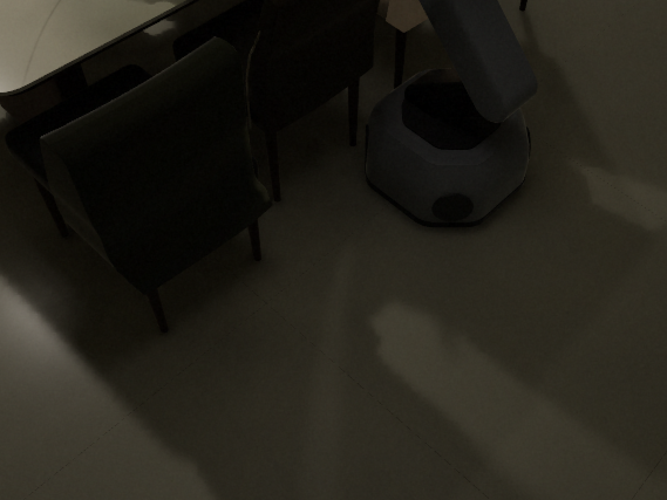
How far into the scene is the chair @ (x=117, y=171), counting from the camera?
6.1 feet.
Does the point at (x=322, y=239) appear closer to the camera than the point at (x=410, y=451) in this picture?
Nope.
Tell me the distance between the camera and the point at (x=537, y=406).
8.1 feet.
